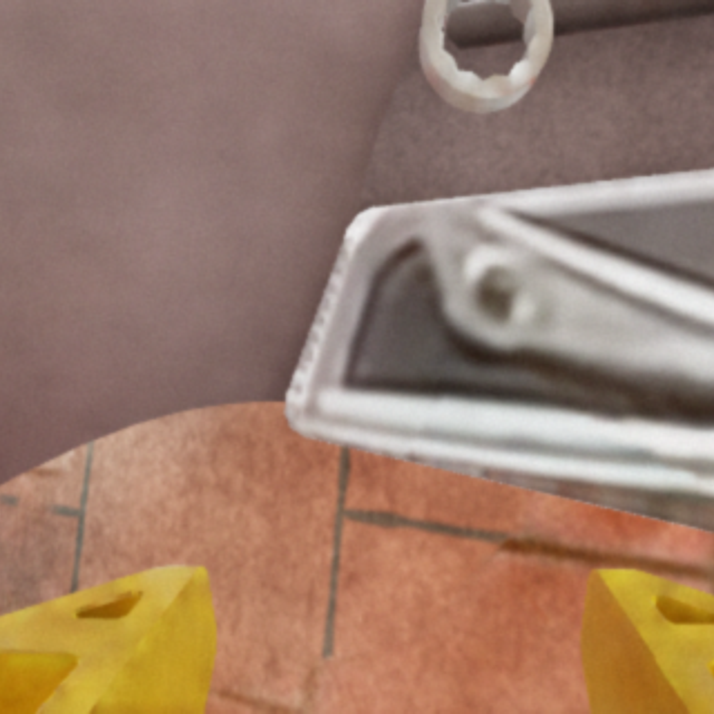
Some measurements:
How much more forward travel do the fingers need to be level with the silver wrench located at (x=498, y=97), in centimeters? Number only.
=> 5.6
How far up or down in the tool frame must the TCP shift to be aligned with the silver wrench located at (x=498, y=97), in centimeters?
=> 4.6 up
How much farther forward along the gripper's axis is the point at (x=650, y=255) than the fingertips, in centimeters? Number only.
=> 12.6
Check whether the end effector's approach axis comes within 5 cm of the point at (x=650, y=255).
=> No.
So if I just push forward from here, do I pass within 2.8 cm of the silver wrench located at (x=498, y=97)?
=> No.
